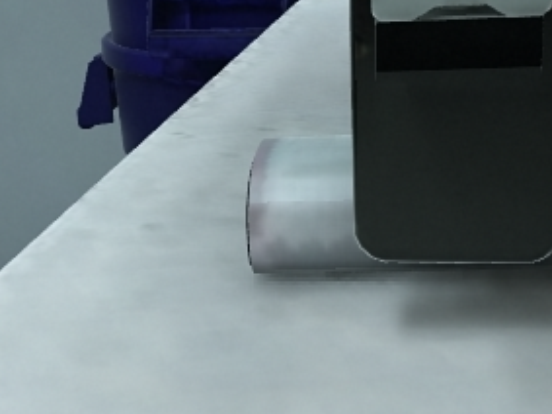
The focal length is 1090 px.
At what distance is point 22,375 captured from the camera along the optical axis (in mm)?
123

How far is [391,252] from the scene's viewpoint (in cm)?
12.0

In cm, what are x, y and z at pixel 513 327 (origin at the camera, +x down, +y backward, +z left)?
(1.4, -12.9, -2.8)

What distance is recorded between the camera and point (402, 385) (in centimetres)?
11.6

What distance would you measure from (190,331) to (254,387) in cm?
1.8

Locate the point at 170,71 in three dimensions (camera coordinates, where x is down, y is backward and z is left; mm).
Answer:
(-177, -1424, 138)

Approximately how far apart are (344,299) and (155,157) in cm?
8.6

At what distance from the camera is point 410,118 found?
0.115m

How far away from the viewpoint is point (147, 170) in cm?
20.7

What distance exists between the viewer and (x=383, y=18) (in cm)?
10.4

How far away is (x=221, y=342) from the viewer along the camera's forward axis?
12.9 centimetres

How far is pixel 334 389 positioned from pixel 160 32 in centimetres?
127.8

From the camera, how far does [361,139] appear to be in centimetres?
11.7

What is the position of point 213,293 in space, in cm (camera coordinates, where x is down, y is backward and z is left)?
(1.2, -14.4, 0.8)

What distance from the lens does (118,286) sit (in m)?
0.149
